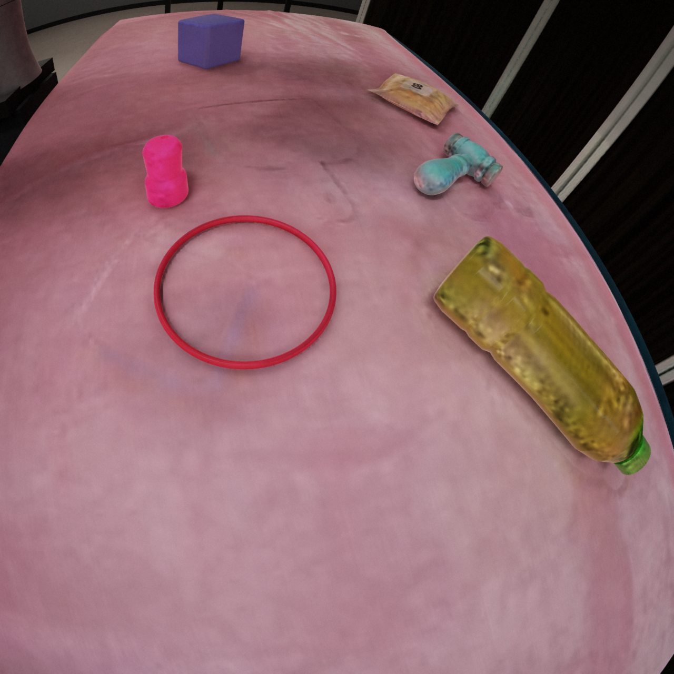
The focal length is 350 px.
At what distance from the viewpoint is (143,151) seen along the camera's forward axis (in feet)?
0.602

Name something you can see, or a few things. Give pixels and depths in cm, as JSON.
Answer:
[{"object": "bottle", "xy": [530, 357], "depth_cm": 18.5}, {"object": "red ring", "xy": [209, 224], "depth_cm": 21.8}, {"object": "small pink cylinder", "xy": [161, 186], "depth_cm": 20.4}, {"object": "blue cube", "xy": [194, 38], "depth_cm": 31.1}, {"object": "turquoise toy hammer", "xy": [467, 151], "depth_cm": 31.6}, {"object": "yellow food bag", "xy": [428, 99], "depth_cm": 38.9}]

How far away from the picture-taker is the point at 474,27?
2.531ft

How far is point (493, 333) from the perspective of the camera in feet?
0.634

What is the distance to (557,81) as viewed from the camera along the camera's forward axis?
0.703 metres

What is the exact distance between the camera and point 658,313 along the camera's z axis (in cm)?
51.5

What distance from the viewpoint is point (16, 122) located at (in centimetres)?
26.7

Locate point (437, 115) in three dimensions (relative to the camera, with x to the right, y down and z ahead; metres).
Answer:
(0.137, -0.302, 0.390)

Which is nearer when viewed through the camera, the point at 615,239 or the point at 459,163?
the point at 459,163

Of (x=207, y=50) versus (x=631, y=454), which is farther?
(x=207, y=50)

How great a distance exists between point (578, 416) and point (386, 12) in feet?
4.056

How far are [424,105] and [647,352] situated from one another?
0.433 meters

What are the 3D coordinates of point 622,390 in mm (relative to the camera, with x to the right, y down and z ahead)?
(184, 35, 168)

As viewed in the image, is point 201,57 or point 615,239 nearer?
point 201,57

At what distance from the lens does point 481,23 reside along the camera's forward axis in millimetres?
752

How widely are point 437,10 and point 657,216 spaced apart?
0.916 metres

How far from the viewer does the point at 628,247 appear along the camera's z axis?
0.586 metres

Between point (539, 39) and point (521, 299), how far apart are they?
1289mm
